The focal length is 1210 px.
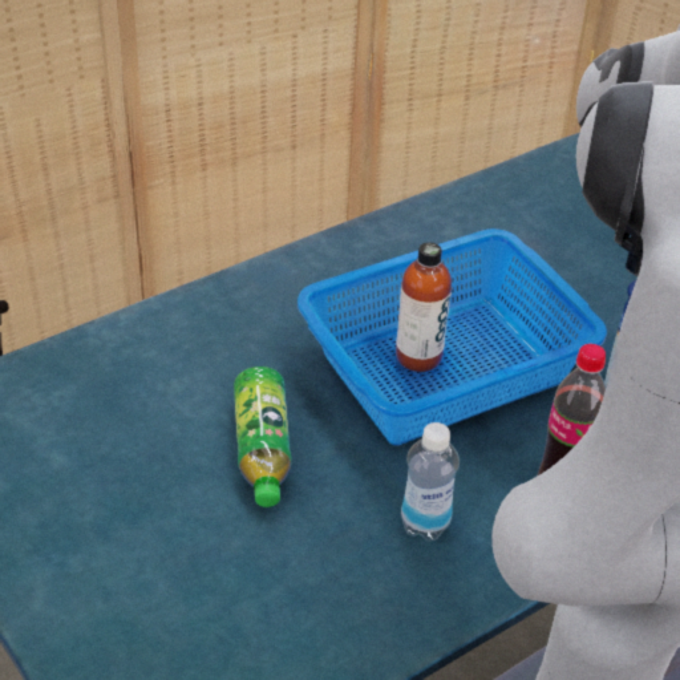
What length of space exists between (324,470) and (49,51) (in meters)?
1.019

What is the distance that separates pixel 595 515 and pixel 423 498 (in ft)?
1.531

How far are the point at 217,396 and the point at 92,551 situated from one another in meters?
0.293

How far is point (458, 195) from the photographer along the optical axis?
1.994 metres

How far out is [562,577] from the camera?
0.980 m

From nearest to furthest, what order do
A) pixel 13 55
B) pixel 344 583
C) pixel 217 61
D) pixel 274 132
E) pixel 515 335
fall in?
pixel 344 583 → pixel 515 335 → pixel 13 55 → pixel 217 61 → pixel 274 132

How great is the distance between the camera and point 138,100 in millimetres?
2267

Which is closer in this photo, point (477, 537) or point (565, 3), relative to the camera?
point (477, 537)

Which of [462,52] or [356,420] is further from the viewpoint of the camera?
[462,52]

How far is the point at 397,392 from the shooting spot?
5.412ft

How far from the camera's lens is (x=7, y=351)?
2.455 m

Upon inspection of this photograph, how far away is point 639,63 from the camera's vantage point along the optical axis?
107.8 centimetres

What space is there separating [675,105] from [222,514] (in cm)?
81.8

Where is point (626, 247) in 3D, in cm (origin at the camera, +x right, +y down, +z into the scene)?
(34.0, -11.0, 144.2)

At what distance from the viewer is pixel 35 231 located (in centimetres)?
232.7

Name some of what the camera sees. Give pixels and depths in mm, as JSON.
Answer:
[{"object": "clear water bottle", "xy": [425, 504], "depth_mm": 1412}, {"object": "green tea bottle", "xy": [267, 416], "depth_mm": 1519}, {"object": "blue basket", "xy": [379, 408], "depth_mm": 1483}]

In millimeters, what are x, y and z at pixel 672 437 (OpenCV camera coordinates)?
(245, 72, 893)

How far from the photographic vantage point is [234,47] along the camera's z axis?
2304mm
